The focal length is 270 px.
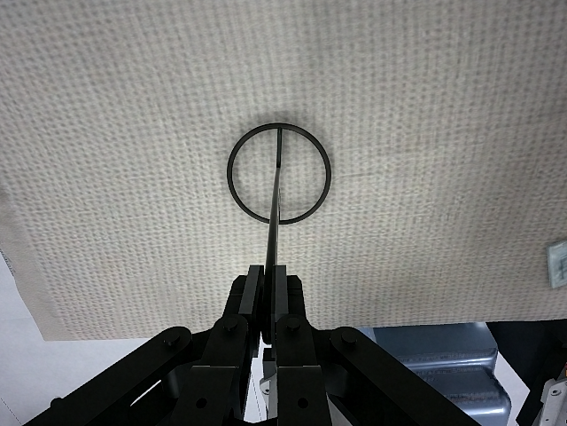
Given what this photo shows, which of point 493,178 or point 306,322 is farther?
point 493,178

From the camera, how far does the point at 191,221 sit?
39.0 centimetres

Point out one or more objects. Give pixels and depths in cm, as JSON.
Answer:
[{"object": "black toilet paper stand", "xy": [274, 216], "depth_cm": 19.5}]

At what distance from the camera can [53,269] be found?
42.7 cm

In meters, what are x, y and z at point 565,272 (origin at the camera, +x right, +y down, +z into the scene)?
(0.414, 0.088, 0.403)

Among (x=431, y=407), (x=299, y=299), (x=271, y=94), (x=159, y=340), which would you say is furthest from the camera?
(x=271, y=94)

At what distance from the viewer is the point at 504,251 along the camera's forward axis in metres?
0.40

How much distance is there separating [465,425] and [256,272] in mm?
87

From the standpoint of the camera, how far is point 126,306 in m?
0.46

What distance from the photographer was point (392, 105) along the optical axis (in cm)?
32.4

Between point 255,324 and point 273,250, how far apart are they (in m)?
0.05

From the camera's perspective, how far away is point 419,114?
32.8 centimetres

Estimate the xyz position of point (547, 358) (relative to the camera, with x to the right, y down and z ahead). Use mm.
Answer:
(465, 255, 484)

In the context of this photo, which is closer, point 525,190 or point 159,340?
point 159,340

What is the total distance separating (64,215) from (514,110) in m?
0.60

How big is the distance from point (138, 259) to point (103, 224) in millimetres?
71

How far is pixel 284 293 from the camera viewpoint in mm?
114

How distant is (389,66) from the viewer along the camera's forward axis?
12.12 inches
